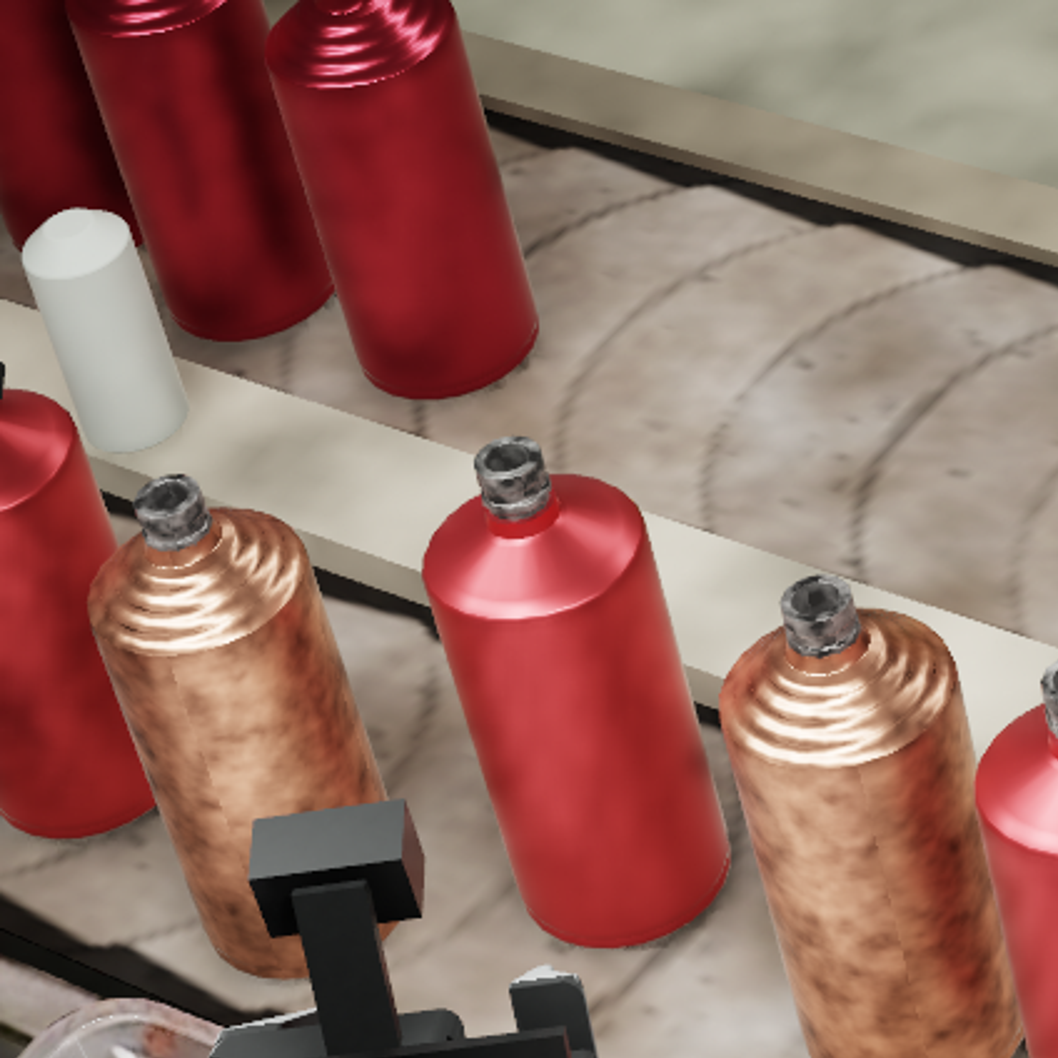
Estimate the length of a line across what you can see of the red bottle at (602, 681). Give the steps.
True size ≈ 7.9 cm
Edges: (467, 723), (681, 657)
Apparent size = sqrt((681 - 467)^2 + (723 - 657)^2) = 224 px
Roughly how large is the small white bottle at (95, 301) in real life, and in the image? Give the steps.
True size ≈ 10.8 cm
Edges: (63, 212), (148, 449)
Apparent size = sqrt((148 - 63)^2 + (449 - 212)^2) = 252 px
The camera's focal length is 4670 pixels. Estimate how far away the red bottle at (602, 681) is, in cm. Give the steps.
Distance = focal length * true size / apparent size = 4670 * 7.9 / 224 = 164.7 cm
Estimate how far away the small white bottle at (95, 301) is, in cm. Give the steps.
Distance = focal length * true size / apparent size = 4670 * 10.8 / 252 = 200.1 cm
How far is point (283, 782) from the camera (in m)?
1.650
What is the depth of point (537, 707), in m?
1.614
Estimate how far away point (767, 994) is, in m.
1.663
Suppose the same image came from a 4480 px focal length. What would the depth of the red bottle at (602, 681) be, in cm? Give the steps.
Distance = focal length * true size / apparent size = 4480 * 7.9 / 224 = 158.0 cm
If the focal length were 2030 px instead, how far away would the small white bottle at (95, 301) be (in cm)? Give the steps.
Distance = focal length * true size / apparent size = 2030 * 10.8 / 252 = 87.0 cm
